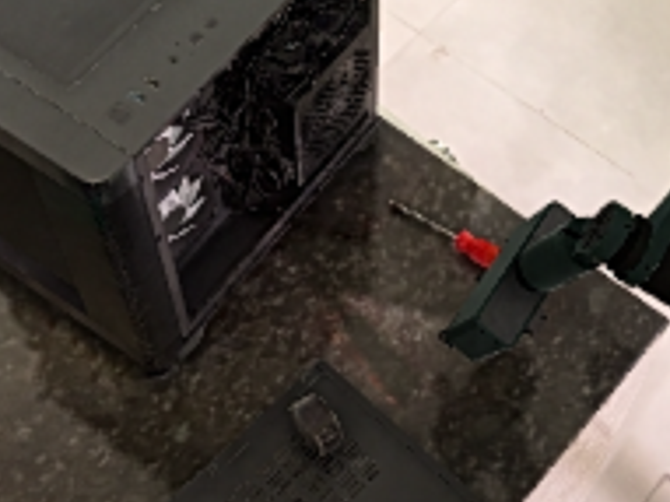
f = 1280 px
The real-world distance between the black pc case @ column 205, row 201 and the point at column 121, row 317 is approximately 0.17 metres.
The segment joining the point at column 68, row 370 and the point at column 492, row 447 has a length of 0.44 metres.
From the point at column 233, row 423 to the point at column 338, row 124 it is 0.33 metres.
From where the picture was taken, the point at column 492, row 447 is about 1.29 metres away.
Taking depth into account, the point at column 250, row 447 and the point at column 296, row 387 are 0.08 metres apart.
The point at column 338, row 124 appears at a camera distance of 1.38 metres.
